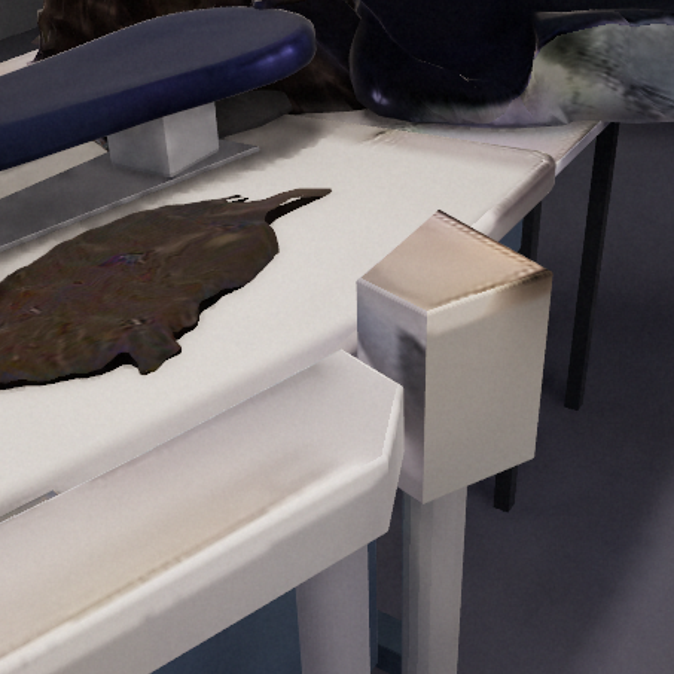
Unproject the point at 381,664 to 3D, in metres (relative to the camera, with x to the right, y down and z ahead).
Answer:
(0.067, 0.504, 1.470)

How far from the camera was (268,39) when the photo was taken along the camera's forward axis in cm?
122.7

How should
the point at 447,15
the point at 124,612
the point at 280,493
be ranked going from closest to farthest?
the point at 124,612
the point at 280,493
the point at 447,15

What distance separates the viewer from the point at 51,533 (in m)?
0.59

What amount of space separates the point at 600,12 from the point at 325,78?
39.9 centimetres

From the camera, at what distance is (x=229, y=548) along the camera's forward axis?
1.891 ft

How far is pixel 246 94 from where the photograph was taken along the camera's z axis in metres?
1.45

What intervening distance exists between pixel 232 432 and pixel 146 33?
0.80m

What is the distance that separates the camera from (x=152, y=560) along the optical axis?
0.56 m

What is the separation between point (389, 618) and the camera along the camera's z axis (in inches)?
58.72

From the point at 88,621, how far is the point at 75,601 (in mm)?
18

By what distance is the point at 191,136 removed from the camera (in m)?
1.24

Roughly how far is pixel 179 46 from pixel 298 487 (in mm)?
794

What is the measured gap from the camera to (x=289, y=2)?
1.37 meters

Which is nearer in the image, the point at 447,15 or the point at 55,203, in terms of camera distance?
the point at 55,203

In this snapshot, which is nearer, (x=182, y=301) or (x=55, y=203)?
(x=182, y=301)

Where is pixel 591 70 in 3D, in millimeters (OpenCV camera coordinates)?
(344, -363, 1342)
